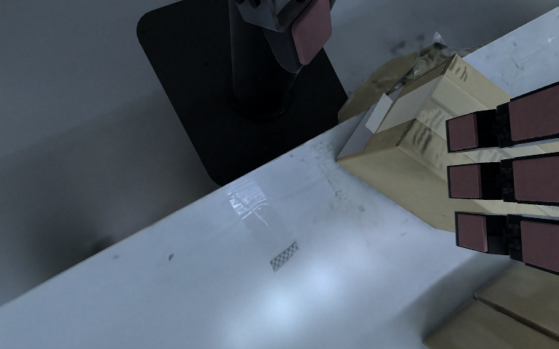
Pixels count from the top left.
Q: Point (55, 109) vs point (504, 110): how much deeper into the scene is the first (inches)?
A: About 32.8 inches
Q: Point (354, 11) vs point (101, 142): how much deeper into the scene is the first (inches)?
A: About 10.0 inches
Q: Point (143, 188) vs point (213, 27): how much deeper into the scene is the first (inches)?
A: About 11.9 inches
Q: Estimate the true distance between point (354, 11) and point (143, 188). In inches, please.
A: About 56.0 inches
